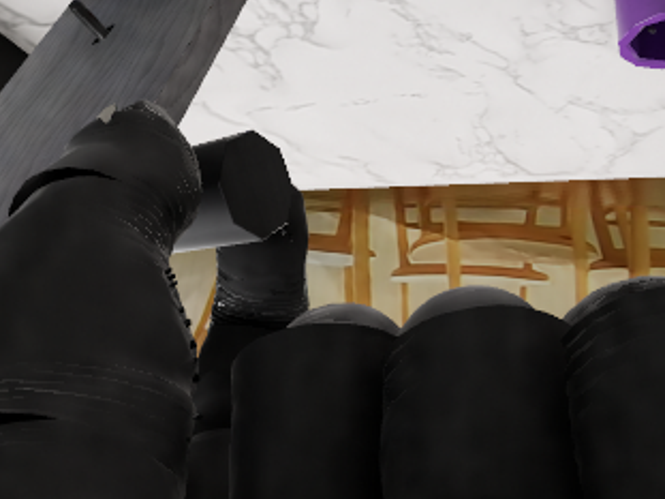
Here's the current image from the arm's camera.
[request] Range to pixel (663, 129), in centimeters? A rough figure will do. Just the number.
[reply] 42
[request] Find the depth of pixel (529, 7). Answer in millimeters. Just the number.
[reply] 316
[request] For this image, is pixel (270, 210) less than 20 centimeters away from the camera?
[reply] yep
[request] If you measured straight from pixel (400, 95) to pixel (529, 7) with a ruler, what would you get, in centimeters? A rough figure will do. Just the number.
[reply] 11
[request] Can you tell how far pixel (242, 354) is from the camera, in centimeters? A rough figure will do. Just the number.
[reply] 7
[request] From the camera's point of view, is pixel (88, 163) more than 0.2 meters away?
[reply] nope
